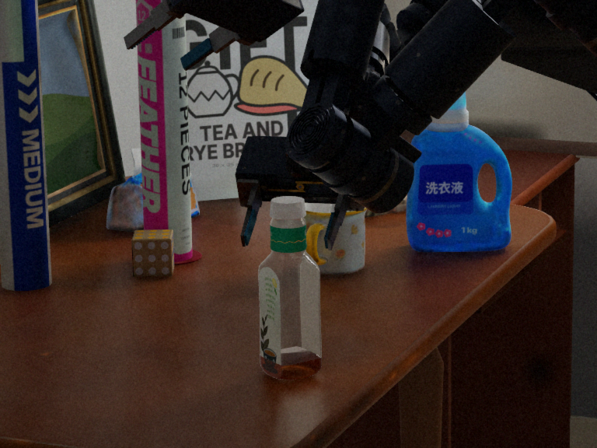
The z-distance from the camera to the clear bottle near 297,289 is 7.4ft.
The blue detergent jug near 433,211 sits 9.2ft from the camera.
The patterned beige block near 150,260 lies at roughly 8.9ft from the camera.
